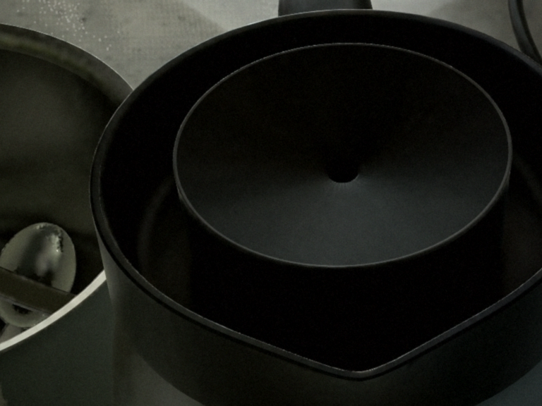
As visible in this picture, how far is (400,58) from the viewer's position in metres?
0.509

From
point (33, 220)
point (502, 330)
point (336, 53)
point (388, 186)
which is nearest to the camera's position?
point (502, 330)

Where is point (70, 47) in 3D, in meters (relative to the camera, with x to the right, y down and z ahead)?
(-0.069, -0.054, 0.638)

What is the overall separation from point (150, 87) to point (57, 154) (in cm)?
16.6

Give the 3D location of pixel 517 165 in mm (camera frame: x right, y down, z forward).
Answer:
(69, -11, 521)

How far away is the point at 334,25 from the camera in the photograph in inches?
21.04

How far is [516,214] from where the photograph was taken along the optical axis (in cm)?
50.7

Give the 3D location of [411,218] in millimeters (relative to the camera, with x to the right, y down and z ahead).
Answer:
(35, 4, 465)

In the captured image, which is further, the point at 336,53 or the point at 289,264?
the point at 336,53

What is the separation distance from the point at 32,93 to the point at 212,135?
18.3cm

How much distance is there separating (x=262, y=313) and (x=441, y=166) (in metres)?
0.060

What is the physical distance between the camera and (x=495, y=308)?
1.457 feet

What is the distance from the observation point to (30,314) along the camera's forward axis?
0.683 meters

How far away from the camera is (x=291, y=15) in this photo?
1.749ft

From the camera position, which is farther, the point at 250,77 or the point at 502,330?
the point at 250,77

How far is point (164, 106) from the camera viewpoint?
20.57 inches

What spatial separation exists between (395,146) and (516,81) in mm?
49

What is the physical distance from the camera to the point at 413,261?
17.85 inches

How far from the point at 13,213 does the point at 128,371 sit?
0.213m

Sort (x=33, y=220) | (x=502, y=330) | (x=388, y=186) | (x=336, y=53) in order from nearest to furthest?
(x=502, y=330), (x=388, y=186), (x=336, y=53), (x=33, y=220)

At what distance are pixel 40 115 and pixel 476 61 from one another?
19.9cm

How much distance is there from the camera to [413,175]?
0.480 metres

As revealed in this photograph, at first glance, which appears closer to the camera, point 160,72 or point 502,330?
point 502,330
